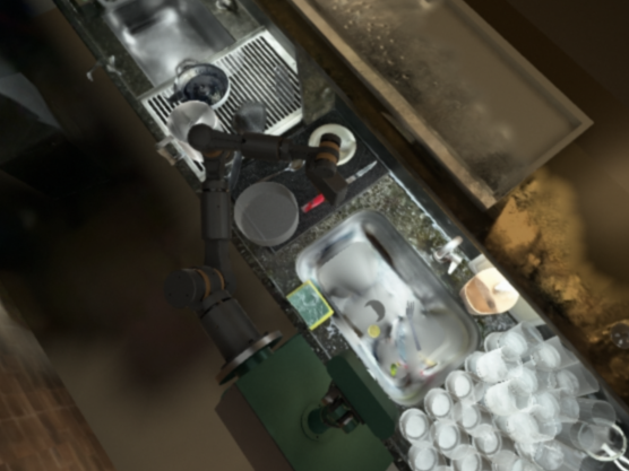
Please tell me the depth of the leaning glass at (553,404) as seen from the camera. Answer in centimetres. Answer in a sentence.

It's roughly 86.2 cm from the lens.

Please tell me whether the round dark container at (199,77) or the rectangular tray at (457,111) is farther from the camera. Answer in a sentence.

The round dark container is the farther one.

Let me know the depth of the point at (98,16). Answer in centimetres. Answer in a sentence.

It's roughly 146.9 cm from the lens.

What's the depth of the point at (394,61) in this frame? Answer in centimetres. Tell me briefly.

Close to 81.2 cm.

